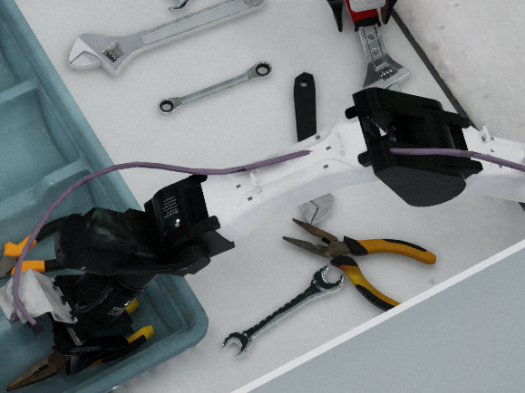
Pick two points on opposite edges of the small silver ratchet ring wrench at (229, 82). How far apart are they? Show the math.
Physical size: about 14.3 cm
Endpoints: (158, 109), (271, 67)
Size in pixels = sqrt((271 - 158)^2 + (109 - 67)^2) = 121 px
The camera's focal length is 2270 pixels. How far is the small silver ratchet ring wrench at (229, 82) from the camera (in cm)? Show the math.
Distance from the camera = focal length * physical size / size in pixels = 2270 * 14.3 / 121 = 268.3 cm
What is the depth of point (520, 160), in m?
2.347
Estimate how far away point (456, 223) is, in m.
2.569
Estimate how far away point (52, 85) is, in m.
2.543
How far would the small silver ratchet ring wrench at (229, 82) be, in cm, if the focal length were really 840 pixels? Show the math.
Distance from the camera = focal length * physical size / size in pixels = 840 * 14.3 / 121 = 99.3 cm
